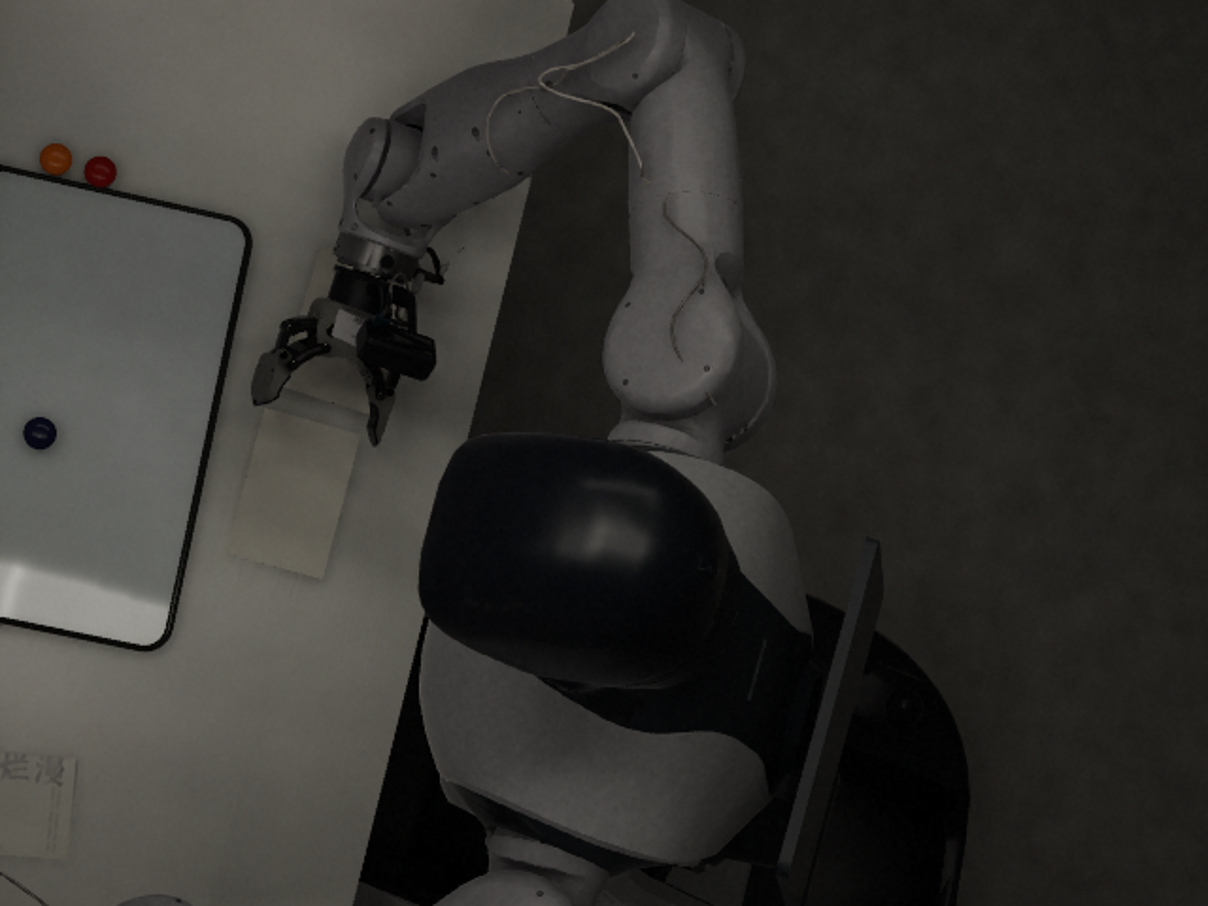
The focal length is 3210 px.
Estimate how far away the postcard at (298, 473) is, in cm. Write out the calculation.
Actual size: about 14.2 cm
Edges: (274, 565), (313, 421)
Apparent size = sqrt((313 - 274)^2 + (565 - 421)^2) = 149 px
Depth = focal length * actual size / apparent size = 3210 * 14.2 / 149 = 305.9 cm
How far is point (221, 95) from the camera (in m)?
3.043
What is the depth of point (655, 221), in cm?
257.3
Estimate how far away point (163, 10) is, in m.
3.045
